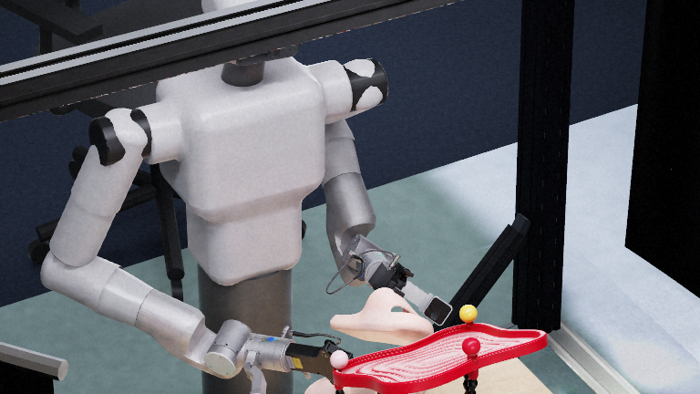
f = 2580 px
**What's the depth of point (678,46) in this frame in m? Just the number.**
5.74

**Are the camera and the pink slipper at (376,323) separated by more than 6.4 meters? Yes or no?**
No.

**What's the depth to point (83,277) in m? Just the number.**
4.46

